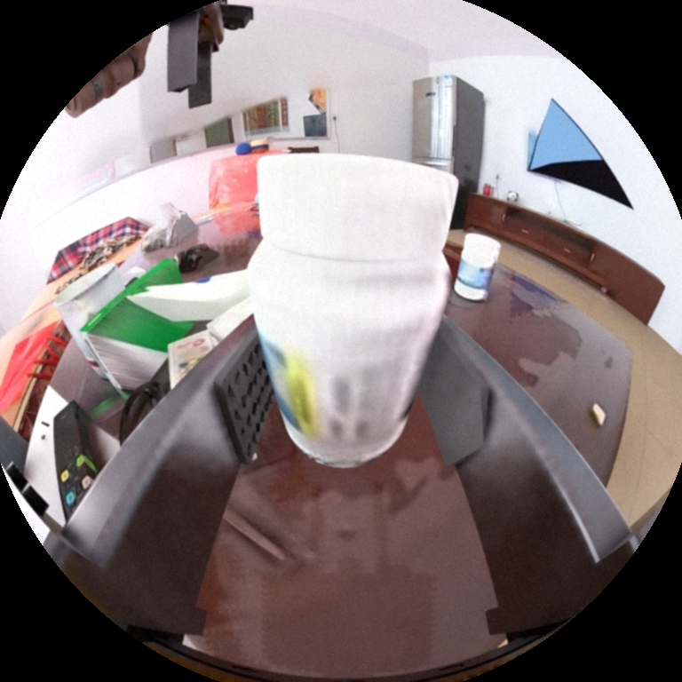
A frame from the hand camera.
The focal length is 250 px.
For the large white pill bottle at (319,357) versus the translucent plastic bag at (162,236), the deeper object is the translucent plastic bag.
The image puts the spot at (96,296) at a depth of 14.3 centimeters.
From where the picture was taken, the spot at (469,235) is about 25.3 centimeters away.
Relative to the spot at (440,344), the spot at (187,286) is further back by 12.0 centimeters.
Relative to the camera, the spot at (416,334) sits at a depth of 4.3 centimeters.
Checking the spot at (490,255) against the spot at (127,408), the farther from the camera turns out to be the spot at (490,255).
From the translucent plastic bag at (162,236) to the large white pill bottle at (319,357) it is 78.0 centimeters.
